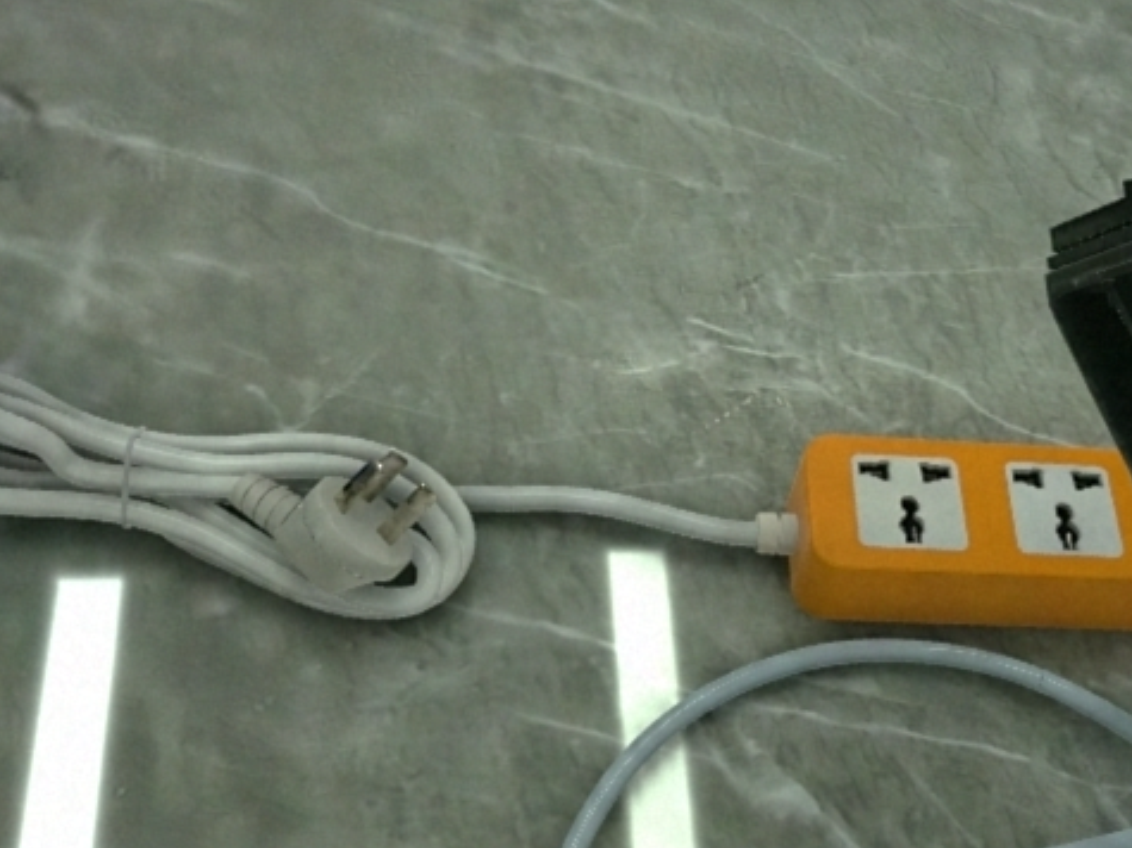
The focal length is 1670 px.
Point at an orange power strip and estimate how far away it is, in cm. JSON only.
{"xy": [1028, 530], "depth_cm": 51.4}
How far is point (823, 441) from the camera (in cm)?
52.1
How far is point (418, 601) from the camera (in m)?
0.482
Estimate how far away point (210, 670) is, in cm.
47.5
